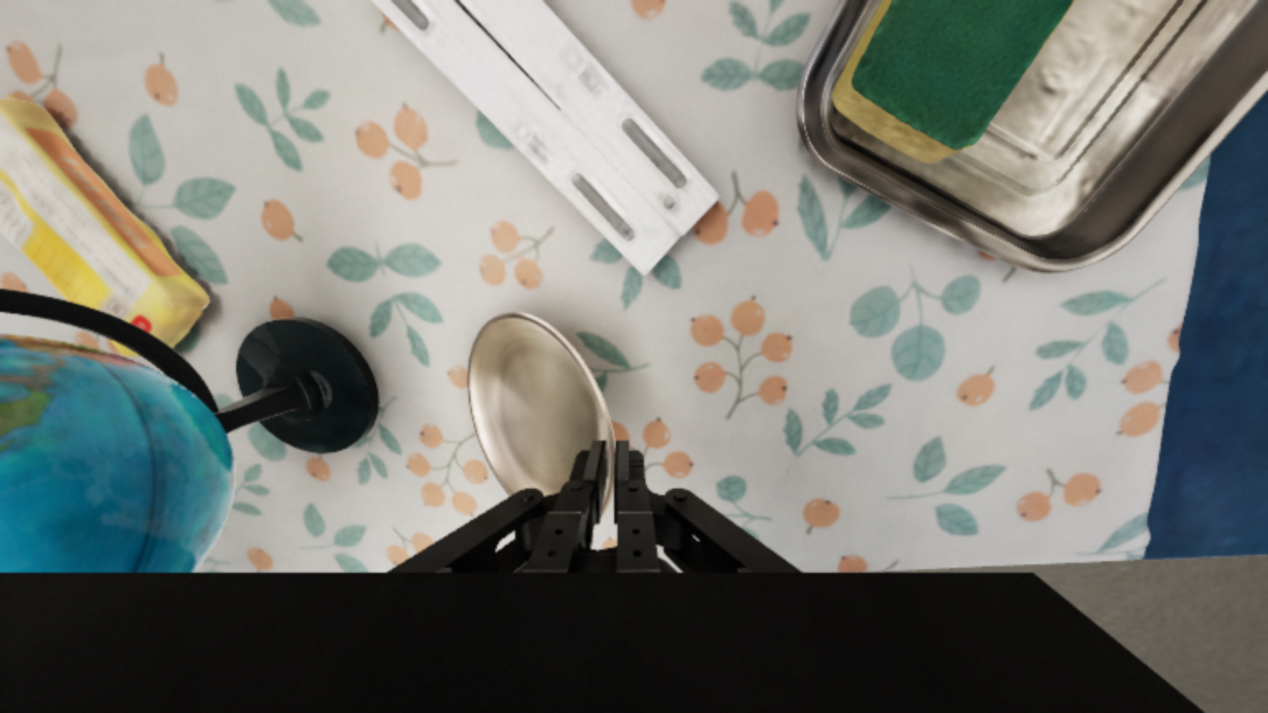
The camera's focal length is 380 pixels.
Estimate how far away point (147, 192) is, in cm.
25.8
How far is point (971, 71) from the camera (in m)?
0.169
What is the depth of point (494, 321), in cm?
23.2
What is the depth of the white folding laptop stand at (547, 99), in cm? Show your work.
True size ≈ 6.0 cm
Edge pixels: (508, 138), (592, 55)
Size in pixels = sqrt((592 - 508)^2 + (138 - 55)^2) = 118 px
Distance from the camera = focal length * true size / size in pixels = 380 * 6.0 / 118 = 19.3 cm
